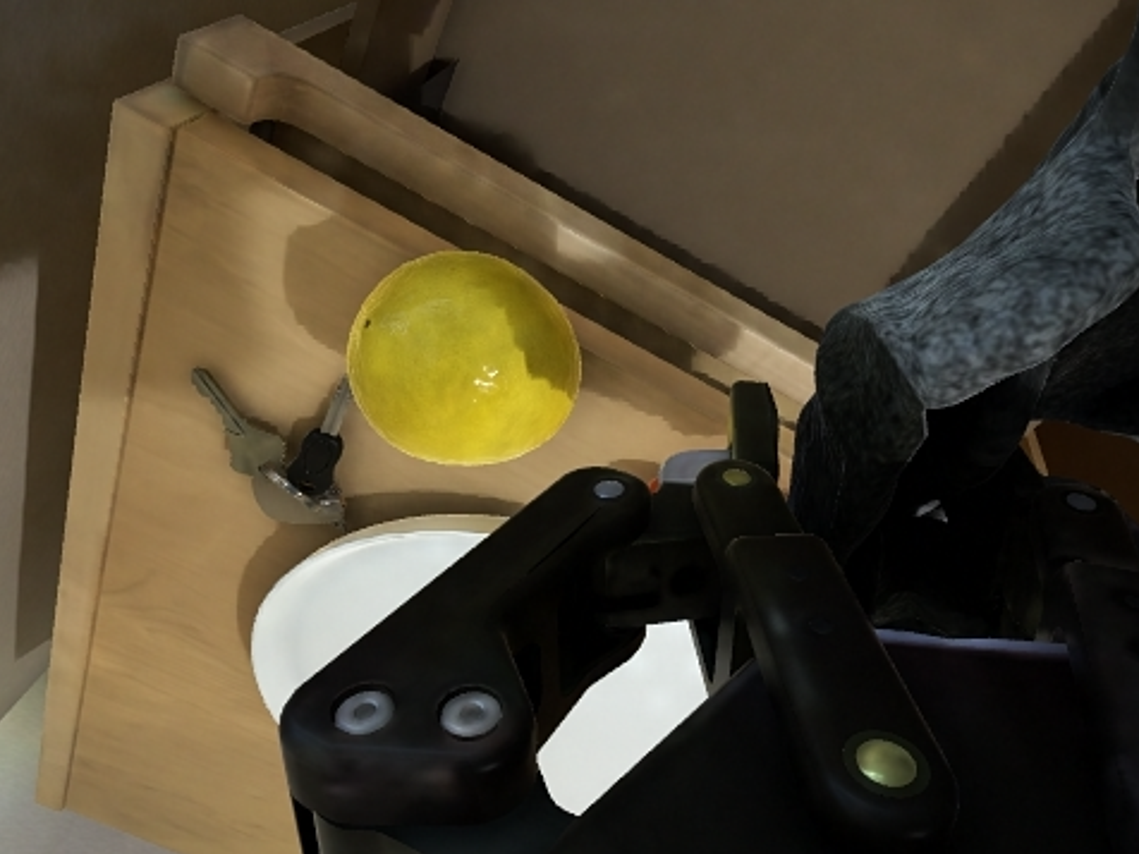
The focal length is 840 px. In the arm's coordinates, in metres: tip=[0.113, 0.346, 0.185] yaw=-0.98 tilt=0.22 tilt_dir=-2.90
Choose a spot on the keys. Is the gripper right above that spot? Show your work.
Keys: pixel (247, 436)
Going straight down, the gripper lands at: (842, 69)
Gap right in the image ≈ -0.218 m
Gap up in the image ≈ -0.108 m
Image right, in the arm's axes = (cos(yaw), sin(yaw)) = (cos(-0.98), sin(-0.98)) = (0.557, -0.830)
Image up, in the arm's axes = (-sin(yaw), cos(yaw)) = (0.830, 0.557)
Move = gap right · image right + gap up · image up = -0.218 · (0.557, -0.830) + (-0.108) · (0.830, 0.557) = (-0.211, 0.121) m
New position = tip + move = (0.113, 0.346) + (-0.211, 0.121) = (-0.098, 0.467) m
Length of the move = √((-0.211)² + 0.121²) = 0.243 m
Lined up (within 0.02 m)? 0.243 ≥ 0.02, so no
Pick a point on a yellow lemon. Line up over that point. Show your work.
Yellow lemon: pixel (494, 391)
Going straight down, the gripper lands at: (842, 69)
Gap right in the image ≈ -0.094 m
Gap up in the image ≈ -0.034 m
Image right, in the arm's axes = (cos(yaw), sin(yaw)) = (cos(-0.98), sin(-0.98)) = (0.557, -0.830)
Image up, in the arm's axes = (-sin(yaw), cos(yaw)) = (0.830, 0.557)
Move = gap right · image right + gap up · image up = -0.094 · (0.557, -0.830) + (-0.034) · (0.830, 0.557) = (-0.081, 0.059) m
New position = tip + move = (0.113, 0.346) + (-0.081, 0.059) = (0.032, 0.405) m
Length of the move = √((-0.081)² + 0.059²) = 0.100 m
Lined up already (within 0.02 m)? 0.100 ≥ 0.02, so no
